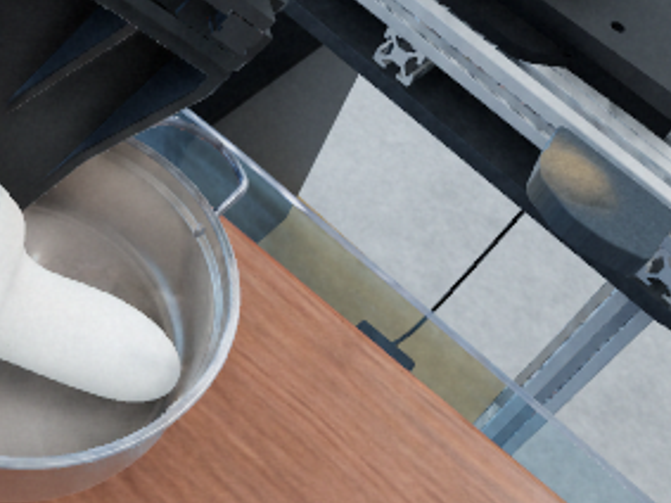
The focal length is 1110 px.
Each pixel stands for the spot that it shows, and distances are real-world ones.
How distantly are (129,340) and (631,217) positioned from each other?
0.763 ft

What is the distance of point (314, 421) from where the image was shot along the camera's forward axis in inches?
12.71

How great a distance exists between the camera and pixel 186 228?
272mm

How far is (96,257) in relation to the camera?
11.21 inches

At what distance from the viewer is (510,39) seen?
44.4 cm

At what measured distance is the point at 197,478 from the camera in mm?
300

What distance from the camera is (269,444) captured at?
0.313 metres

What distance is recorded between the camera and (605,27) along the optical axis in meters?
0.442

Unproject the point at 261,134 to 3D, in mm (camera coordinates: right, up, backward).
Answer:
(-52, 83, -788)

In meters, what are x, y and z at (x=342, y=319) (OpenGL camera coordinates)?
(0.002, -0.021, -0.348)

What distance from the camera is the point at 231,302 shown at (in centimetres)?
25.4

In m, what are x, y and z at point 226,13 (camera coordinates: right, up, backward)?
(-0.021, 0.046, -0.214)

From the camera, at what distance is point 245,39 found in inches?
8.62
